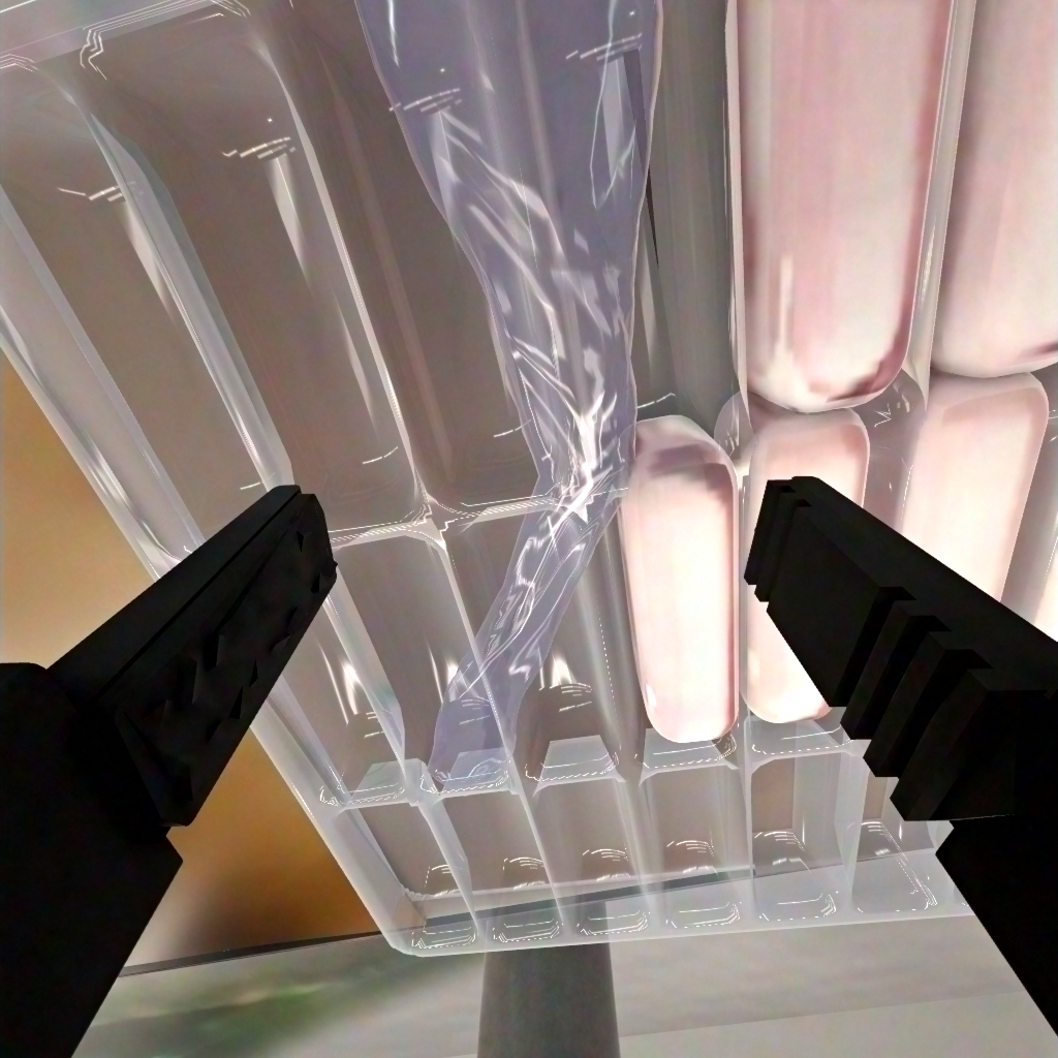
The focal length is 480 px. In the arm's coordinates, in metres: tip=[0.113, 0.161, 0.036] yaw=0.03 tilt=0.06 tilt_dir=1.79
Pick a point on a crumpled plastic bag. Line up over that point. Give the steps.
Crumpled plastic bag: at (553, 265)
Spot straight below the gripper: (541, 433)
Error right in the picture: about 0.002 m
Error up in the picture: about 0.036 m
Picture right, in the arm's axes = (cos(yaw), sin(yaw)) = (cos(0.03), sin(0.03)) = (1.000, 0.030)
Picture up, in the arm's axes = (-sin(yaw), cos(yaw)) = (-0.030, 1.000)
Move = error right * picture right + error up * picture up = 0.002 * (1.000, 0.030) + 0.036 * (-0.030, 1.000) = (0.001, 0.036) m
New position = tip + move = (0.113, 0.161) + (0.001, 0.036) = (0.114, 0.197) m
Distance to move = sqrt(0.001^2 + 0.036^2) = 0.036 m
Lined up before moving (within 0.02 m)? 0.036 >= 0.02, so no
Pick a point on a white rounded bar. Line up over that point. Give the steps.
White rounded bar: at (676, 611)
Spot straight below the gripper: (541, 433)
Error right in the picture: about 0.038 m
Error up in the picture: about -0.050 m
Picture right, in the arm's axes = (cos(yaw), sin(yaw)) = (cos(0.03), sin(0.03)) = (1.000, 0.030)
Picture up, in the arm's axes = (-sin(yaw), cos(yaw)) = (-0.030, 1.000)
Move = error right * picture right + error up * picture up = 0.038 * (1.000, 0.030) + (-0.050) * (-0.030, 1.000) = (0.040, -0.049) m
New position = tip + move = (0.113, 0.161) + (0.040, -0.049) = (0.153, 0.112) m
Distance to move = sqrt(0.040^2 + (-0.049)^2) = 0.063 m
Lined up before moving (within 0.02 m)? 0.063 >= 0.02, so no
